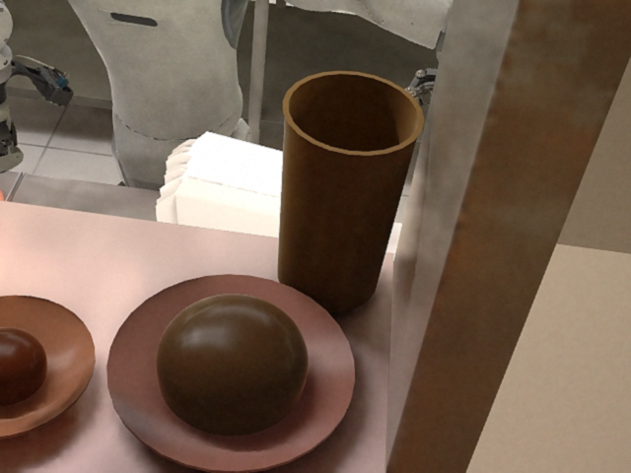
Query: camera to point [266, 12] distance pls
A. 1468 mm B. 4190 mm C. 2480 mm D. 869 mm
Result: C
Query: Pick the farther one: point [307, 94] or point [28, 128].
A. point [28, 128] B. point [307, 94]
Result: A
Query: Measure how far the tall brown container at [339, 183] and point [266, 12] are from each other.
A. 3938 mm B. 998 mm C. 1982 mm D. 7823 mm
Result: C
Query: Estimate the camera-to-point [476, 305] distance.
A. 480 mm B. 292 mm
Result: A
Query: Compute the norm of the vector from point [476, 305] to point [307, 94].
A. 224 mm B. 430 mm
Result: A
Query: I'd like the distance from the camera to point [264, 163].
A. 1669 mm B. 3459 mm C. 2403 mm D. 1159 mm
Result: D
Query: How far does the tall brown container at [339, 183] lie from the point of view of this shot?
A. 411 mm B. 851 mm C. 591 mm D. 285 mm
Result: C
